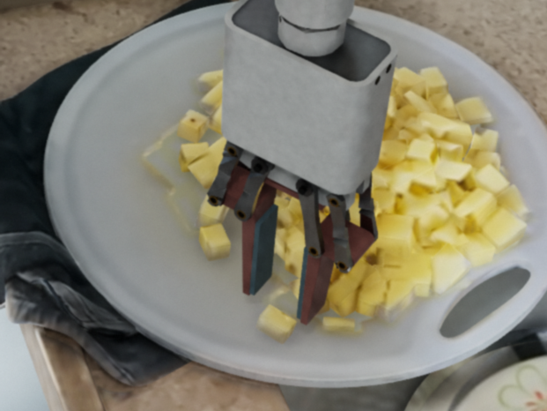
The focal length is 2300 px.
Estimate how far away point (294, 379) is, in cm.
132.4
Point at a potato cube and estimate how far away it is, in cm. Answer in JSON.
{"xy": [274, 321], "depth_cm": 133.4}
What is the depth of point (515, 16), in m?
1.562
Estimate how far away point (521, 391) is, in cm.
149.8
